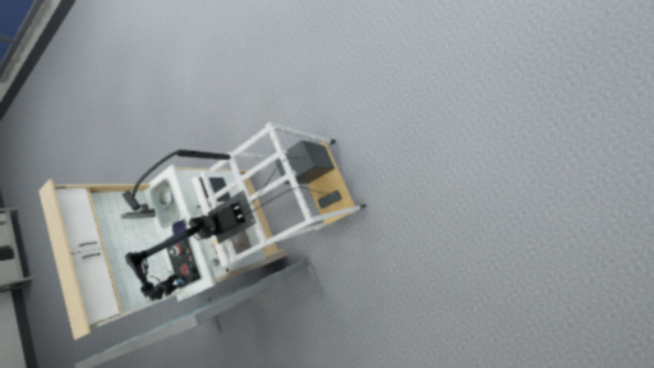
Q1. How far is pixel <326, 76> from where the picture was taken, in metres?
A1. 1.79

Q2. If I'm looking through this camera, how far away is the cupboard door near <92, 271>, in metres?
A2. 1.18

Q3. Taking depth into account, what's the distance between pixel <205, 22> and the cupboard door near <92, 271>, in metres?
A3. 1.98

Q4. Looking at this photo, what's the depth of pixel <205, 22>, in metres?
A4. 2.26

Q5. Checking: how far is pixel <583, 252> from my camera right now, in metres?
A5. 1.24

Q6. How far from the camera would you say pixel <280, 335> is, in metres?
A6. 1.97

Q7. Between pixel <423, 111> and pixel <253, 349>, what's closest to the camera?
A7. pixel <423, 111>

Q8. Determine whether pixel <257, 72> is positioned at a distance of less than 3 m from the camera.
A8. yes

